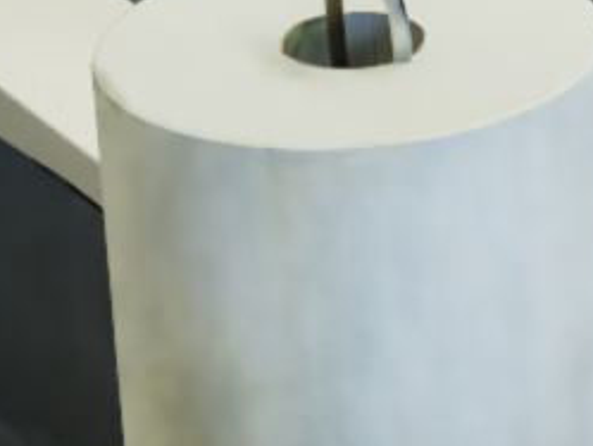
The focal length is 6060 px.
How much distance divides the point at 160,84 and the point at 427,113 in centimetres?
7.9

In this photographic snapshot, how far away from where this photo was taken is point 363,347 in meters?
1.65

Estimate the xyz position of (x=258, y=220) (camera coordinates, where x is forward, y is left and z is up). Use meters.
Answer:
(1.636, 0.010, 0.001)

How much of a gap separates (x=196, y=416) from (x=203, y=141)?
0.284ft

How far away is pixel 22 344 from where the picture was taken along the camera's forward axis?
2534 millimetres

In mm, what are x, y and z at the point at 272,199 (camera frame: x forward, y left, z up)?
(1632, 6, 6)

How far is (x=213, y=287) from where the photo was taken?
1.65 metres

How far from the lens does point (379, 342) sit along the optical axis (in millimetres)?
1645

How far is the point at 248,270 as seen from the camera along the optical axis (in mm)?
1644

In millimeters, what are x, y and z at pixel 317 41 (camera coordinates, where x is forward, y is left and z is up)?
(1707, -6, 51)

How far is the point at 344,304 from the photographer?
1.64m

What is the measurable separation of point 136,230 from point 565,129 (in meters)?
0.12

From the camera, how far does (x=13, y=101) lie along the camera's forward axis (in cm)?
246.9

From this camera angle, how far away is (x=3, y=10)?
2550 mm

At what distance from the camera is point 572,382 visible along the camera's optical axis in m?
1.68
